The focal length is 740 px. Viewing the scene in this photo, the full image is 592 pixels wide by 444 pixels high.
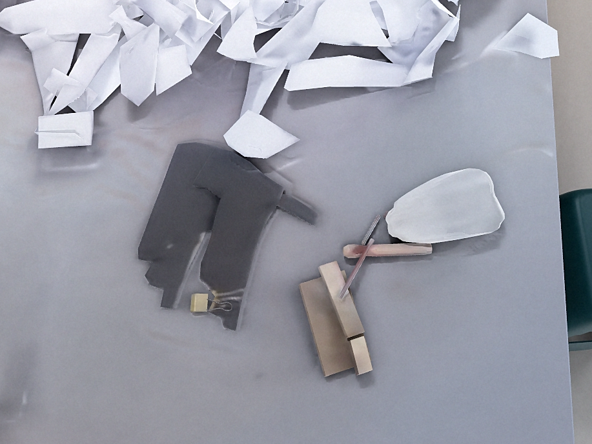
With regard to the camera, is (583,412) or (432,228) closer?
(432,228)

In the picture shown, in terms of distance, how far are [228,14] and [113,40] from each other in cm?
18.4

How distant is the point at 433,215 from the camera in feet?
3.806

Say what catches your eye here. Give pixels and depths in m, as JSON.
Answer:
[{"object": "dark grey cutout", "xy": [181, 231], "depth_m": 1.122}, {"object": "brown strips", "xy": [329, 360], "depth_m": 1.103}, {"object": "bent paper strip", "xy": [76, 133], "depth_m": 1.084}]

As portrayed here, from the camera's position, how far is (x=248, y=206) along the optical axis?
1.146 metres

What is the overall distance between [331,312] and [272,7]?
0.499 m

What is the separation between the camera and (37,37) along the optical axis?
113.6cm

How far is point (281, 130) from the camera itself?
3.741 ft

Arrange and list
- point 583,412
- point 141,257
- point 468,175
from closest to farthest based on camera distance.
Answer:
point 141,257 < point 468,175 < point 583,412

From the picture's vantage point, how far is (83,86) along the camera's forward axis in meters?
1.095

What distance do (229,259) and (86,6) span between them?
17.90 inches

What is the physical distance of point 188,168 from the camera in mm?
1148

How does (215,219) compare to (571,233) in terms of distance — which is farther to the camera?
(571,233)

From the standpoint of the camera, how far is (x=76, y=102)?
110.8 centimetres

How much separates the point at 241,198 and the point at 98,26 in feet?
1.138

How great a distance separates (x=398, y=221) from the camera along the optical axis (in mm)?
1159

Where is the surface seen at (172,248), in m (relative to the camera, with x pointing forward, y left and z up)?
(1.113, 0.188, -0.040)

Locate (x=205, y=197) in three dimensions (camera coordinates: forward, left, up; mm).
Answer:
(1142, 140, 38)
